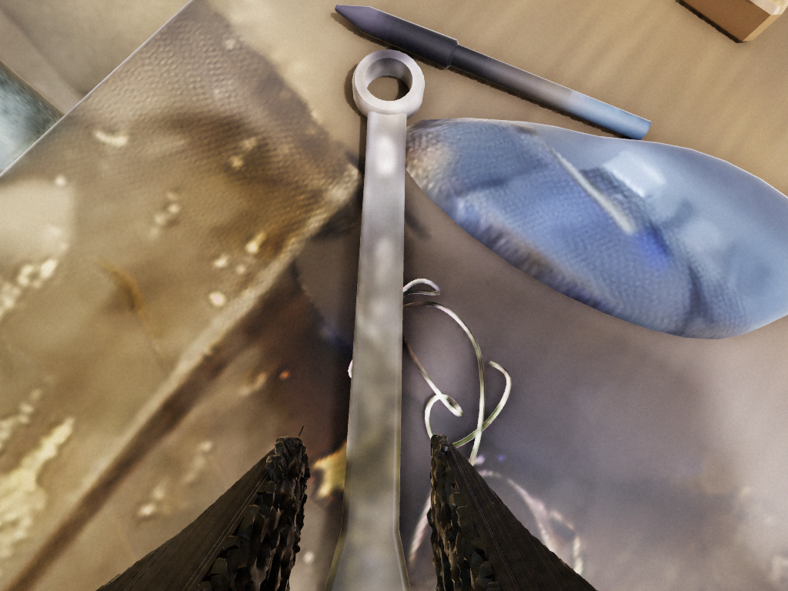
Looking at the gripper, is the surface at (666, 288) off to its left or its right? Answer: Right
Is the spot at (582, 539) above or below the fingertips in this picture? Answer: Below
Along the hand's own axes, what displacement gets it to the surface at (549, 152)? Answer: Right: 6.1 cm / up: 5.8 cm / forward: 8.3 cm
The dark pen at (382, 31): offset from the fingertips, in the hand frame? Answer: Right: 0.3 cm / up: 9.9 cm / forward: 11.2 cm
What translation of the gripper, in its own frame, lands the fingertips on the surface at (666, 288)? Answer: Right: 9.7 cm / up: 1.7 cm / forward: 5.7 cm
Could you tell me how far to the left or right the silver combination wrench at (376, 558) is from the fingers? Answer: Right: 0.1 cm
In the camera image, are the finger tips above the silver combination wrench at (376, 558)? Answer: Yes
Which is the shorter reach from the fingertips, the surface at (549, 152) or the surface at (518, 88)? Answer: The surface at (549, 152)
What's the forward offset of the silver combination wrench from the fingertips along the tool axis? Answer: 1.2 cm
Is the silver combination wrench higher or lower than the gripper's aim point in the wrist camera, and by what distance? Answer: Down: 5.0 cm
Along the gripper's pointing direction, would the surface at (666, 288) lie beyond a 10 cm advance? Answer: No
